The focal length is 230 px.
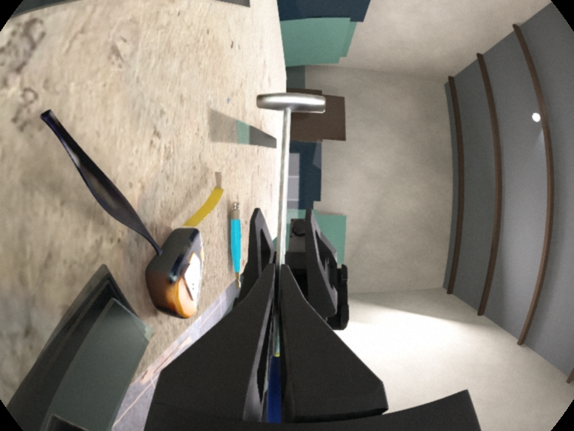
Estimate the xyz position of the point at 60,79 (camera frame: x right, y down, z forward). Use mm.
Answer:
(-124, -74, 69)

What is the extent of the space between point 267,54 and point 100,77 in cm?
79.8

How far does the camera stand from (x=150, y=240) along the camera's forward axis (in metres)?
0.16

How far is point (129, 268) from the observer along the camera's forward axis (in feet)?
0.50

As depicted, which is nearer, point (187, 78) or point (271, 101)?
point (271, 101)

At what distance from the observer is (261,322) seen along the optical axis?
0.198 ft

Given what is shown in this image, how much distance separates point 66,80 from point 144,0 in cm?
11.0

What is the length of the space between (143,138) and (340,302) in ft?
0.73

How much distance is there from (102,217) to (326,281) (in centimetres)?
16.1

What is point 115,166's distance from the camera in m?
0.13

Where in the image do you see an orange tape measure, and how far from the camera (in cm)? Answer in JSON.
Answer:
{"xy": [176, 272], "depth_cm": 17.2}

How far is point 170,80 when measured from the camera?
186mm

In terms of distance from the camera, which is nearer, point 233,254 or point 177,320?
point 177,320

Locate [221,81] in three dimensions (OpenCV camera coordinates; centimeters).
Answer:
(-10.6, -21.5, 32.7)

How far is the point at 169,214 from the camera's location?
215mm

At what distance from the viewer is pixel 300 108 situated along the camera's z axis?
4.69 inches

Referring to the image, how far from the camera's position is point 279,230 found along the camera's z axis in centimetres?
11.0
